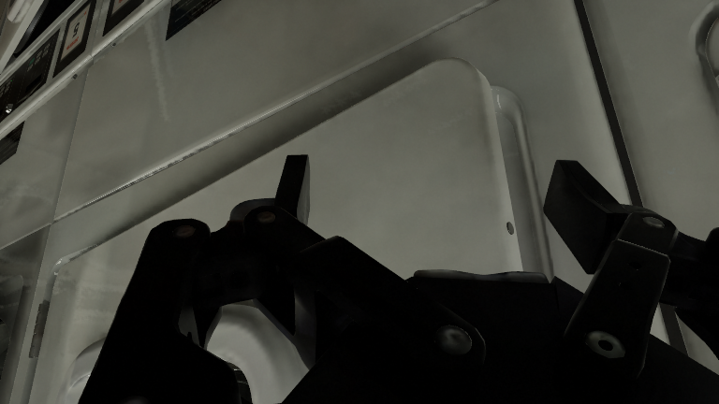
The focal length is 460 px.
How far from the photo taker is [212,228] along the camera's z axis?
354 millimetres

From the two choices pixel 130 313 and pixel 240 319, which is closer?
pixel 130 313

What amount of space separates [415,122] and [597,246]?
130 millimetres

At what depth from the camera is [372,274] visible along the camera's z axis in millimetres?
90

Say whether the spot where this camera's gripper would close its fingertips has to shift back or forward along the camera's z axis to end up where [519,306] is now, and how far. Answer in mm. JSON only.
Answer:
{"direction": "back", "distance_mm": 78}

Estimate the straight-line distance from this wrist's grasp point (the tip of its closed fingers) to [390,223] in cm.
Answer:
6.9

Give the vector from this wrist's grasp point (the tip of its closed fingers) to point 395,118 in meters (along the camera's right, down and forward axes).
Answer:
(-0.004, -0.033, 0.082)

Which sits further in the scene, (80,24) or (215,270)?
(80,24)

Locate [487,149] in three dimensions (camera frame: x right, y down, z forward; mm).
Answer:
(58, -24, 210)

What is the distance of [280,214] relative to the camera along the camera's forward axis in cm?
11.5

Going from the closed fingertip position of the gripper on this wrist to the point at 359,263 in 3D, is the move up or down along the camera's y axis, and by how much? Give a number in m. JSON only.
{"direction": "down", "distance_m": 0.026}

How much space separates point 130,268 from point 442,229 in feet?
1.118

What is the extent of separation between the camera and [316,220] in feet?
0.905

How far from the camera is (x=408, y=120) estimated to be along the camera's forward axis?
247 mm

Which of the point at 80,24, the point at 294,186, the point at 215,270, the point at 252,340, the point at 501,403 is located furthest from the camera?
the point at 80,24

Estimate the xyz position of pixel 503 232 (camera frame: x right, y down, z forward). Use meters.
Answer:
(0.061, 0.013, 0.195)

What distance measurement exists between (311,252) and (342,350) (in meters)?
0.021

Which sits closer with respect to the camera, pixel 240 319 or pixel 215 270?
pixel 215 270

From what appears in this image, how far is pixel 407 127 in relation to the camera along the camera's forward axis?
24.6 centimetres

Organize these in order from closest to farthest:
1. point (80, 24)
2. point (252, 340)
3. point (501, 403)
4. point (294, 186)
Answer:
point (501, 403) < point (294, 186) < point (252, 340) < point (80, 24)

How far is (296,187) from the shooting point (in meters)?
0.134

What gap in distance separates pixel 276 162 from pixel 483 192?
16.3cm

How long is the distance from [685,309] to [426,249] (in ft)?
0.361

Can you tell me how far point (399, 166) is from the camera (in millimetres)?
243

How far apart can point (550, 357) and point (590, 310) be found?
0.011m

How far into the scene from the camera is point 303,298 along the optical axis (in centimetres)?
10.0

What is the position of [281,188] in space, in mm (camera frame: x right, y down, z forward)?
(-23, -4, 134)
